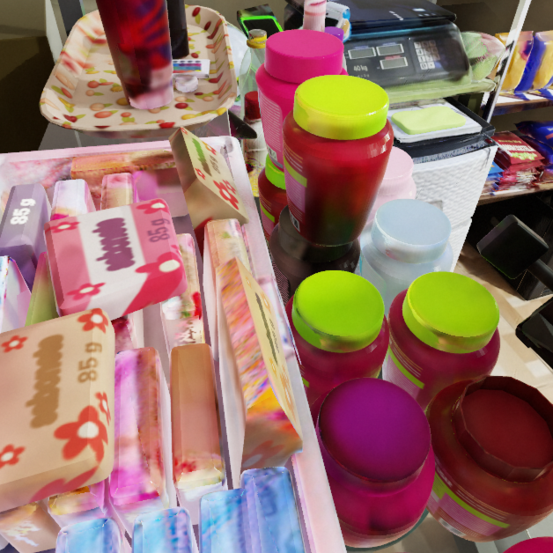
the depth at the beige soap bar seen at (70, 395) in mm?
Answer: 212 mm
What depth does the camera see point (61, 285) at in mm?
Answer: 257 mm
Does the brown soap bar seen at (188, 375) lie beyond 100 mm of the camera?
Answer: yep
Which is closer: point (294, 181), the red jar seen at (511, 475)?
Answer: the red jar seen at (511, 475)
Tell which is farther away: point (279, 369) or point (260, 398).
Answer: point (279, 369)
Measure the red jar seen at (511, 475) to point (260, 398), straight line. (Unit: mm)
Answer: 272 mm
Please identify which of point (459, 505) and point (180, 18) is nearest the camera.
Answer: point (459, 505)
